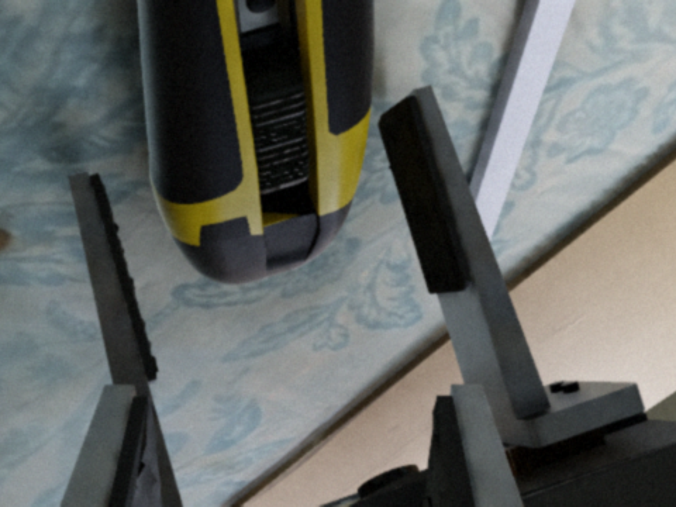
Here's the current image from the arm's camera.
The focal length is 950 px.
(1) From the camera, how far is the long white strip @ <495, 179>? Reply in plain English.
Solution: Somewhere near 268 millimetres.
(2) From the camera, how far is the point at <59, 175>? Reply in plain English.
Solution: Somewhere near 211 millimetres.
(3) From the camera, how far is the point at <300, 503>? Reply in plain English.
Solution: Somewhere near 408 millimetres.
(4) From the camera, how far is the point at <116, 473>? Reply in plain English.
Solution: Somewhere near 111 millimetres.
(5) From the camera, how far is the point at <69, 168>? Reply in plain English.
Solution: Somewhere near 211 millimetres.
